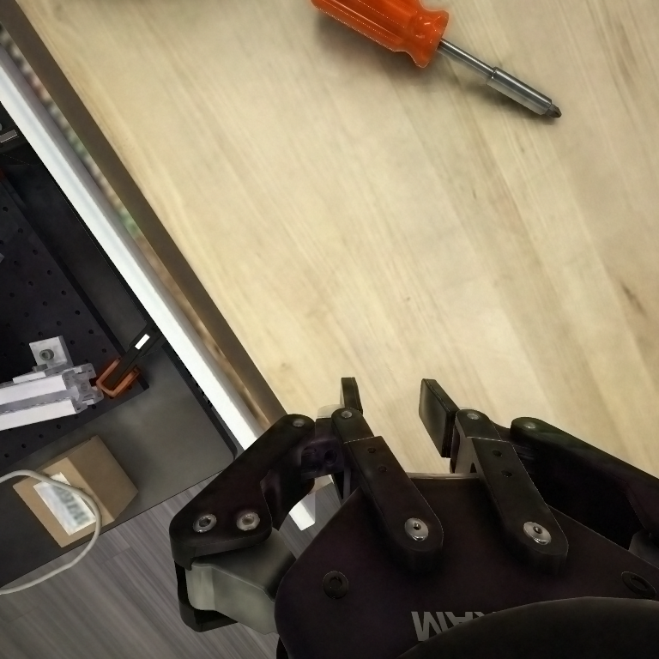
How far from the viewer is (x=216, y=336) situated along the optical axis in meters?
0.339

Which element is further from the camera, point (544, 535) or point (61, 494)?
point (61, 494)

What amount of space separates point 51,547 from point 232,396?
36.8 cm

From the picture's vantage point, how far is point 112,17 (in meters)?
0.214

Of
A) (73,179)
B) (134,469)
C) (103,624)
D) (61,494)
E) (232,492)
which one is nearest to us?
(232,492)

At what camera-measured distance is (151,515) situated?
1214 mm

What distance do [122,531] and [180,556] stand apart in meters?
1.554

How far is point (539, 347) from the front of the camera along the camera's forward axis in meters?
0.264

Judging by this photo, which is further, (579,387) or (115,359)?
(115,359)

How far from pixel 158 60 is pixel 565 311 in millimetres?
355

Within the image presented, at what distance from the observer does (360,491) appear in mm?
88

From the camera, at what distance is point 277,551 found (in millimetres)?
73

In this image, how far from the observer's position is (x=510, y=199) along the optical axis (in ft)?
0.798

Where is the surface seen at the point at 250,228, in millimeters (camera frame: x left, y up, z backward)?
(59, 75, -240)

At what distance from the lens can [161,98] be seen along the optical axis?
22.3 cm

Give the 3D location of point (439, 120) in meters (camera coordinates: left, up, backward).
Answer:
(-0.080, 0.152, -0.232)

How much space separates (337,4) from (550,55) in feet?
0.511

